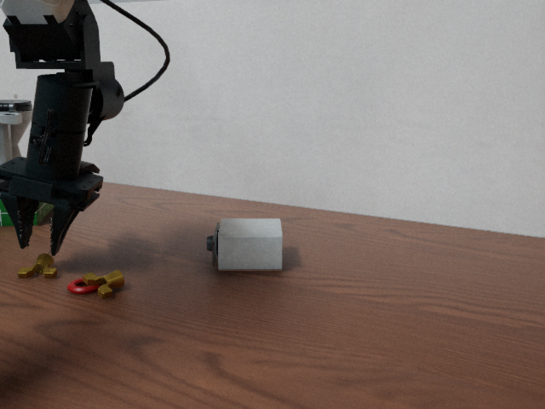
the red ring @ <72, 285> distance from lens: 65.7 centimeters
the red ring @ <72, 285> / the point at <457, 252> distance: 48.9 centimeters
the nut @ <88, 279> depth (from camera): 65.4 centimeters
